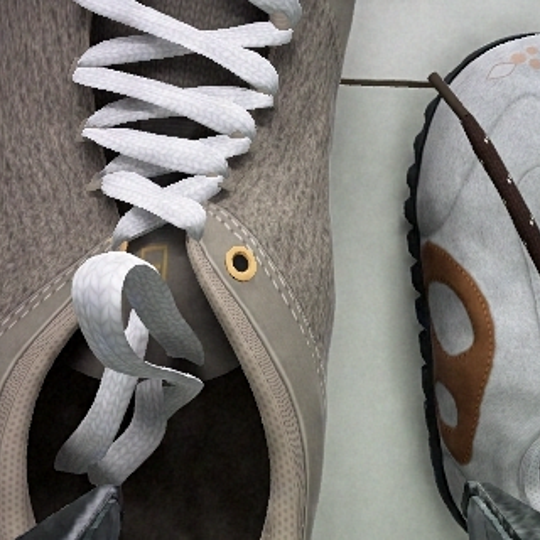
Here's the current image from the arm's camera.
Would the gripper still be short of the spot at pixel (167, 333) after advancing 1 centimetre in the direction it points? (Y/N)
Answer:
Y
Gripper needs to face the spot at pixel (167, 333). What's the shift across and up/down?
Answer:
Translate 2 centimetres left and 1 centimetre up.
how much do i slide the jaws over and up or down so they're lined up on the spot at pixel (186, 243)
Answer:
Move 2 centimetres left and 2 centimetres up.
Compute the distance along the gripper's forward axis from the finger tips to the spot at pixel (186, 243).
Answer:
I'd say 4 centimetres.
